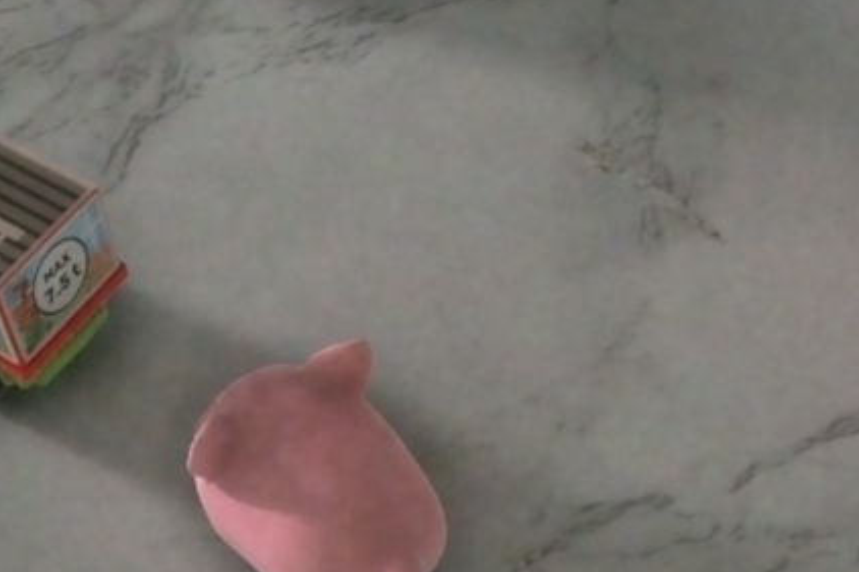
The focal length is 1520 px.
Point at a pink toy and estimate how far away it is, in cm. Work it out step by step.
Position in the image: (320, 454)
Opposite edges: (219, 535), (407, 451)
Apparent span = √((407 − 219)² + (535 − 451)²) = 206 px
Real span ≈ 3.2 cm
Depth = focal length × real span ÷ apparent span = 1520 × 3.2 ÷ 206 = 23.6 cm
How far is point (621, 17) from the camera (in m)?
0.311
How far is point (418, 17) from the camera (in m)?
0.313
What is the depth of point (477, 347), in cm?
26.7
